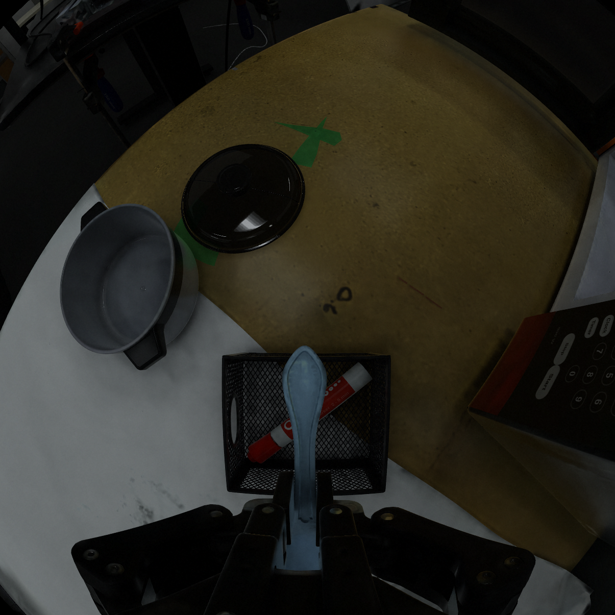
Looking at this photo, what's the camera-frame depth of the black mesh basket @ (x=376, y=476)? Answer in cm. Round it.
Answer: 19 cm
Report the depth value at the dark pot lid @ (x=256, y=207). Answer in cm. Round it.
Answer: 24 cm
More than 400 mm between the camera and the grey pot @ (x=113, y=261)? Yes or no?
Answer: no
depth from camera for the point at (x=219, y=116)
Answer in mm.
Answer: 283 mm
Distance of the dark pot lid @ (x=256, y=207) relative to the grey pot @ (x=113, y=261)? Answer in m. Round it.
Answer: 0.16 m
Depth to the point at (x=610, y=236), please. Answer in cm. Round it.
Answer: 20 cm
